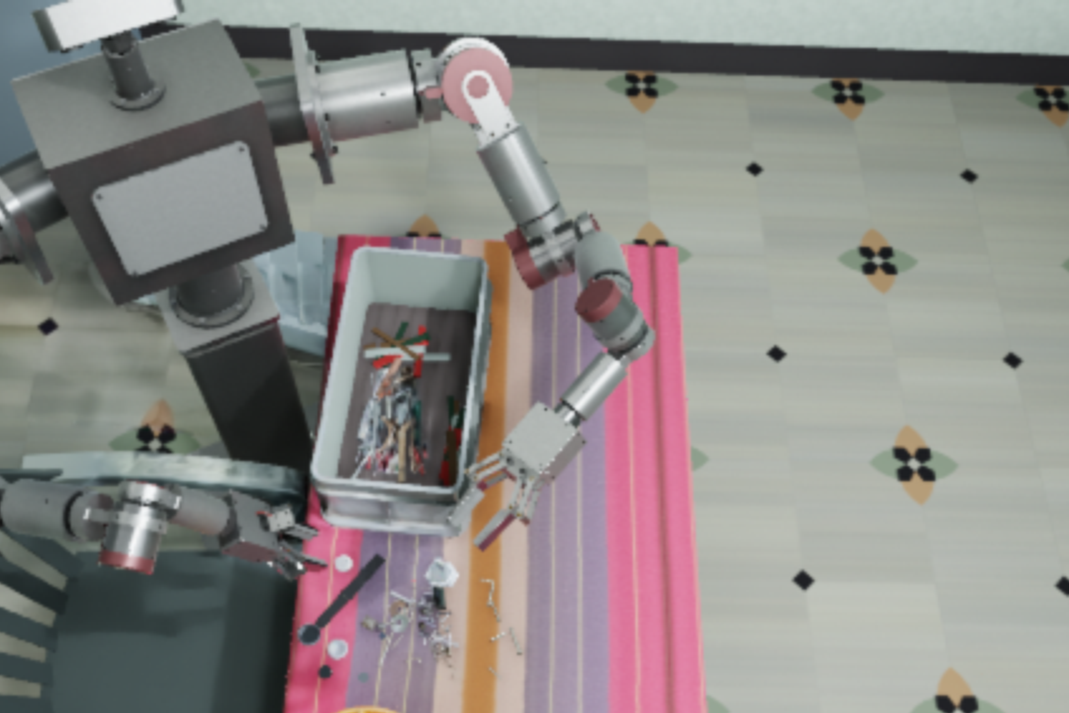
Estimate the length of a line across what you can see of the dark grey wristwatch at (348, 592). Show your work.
Actual span ≈ 18.1 cm
Edge pixels: (300, 642), (382, 559)
Apparent span = √((382 − 300)² + (642 − 559)²) = 117 px
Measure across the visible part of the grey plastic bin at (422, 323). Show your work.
Actual span ≈ 46.8 cm
Edge pixels: (386, 530), (418, 252)
Apparent span = √((418 − 386)² + (530 − 252)²) = 280 px
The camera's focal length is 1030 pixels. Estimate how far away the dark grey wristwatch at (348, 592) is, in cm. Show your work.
Distance = focal length × actual span / apparent span = 1030 × 18.1 / 117 = 159.3 cm
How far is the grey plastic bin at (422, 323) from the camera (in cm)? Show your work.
Distance = focal length × actual span / apparent span = 1030 × 46.8 / 280 = 172.2 cm
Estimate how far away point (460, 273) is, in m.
1.743
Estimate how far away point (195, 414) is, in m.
2.495
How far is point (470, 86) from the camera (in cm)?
135.5
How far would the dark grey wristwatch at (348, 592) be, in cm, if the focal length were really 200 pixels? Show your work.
Distance = focal length × actual span / apparent span = 200 × 18.1 / 117 = 30.9 cm
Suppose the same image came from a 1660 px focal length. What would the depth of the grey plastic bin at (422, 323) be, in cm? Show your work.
Distance = focal length × actual span / apparent span = 1660 × 46.8 / 280 = 277.5 cm
